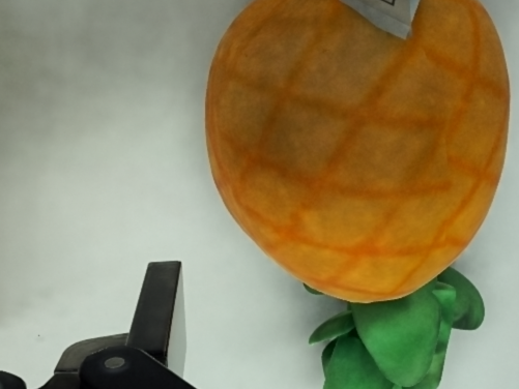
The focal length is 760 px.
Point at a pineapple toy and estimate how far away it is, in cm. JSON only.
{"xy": [345, 60], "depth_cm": 18.1}
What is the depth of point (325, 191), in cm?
18.9
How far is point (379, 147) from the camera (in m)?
0.182
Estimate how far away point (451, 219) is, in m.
0.203
